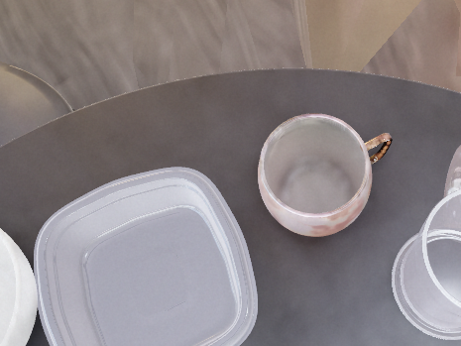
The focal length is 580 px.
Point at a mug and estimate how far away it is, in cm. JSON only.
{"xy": [313, 179], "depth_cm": 56.0}
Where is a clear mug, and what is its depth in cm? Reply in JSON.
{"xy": [457, 248], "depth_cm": 51.2}
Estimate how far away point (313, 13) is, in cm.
151.2
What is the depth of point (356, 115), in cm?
58.5
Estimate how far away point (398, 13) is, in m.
1.500
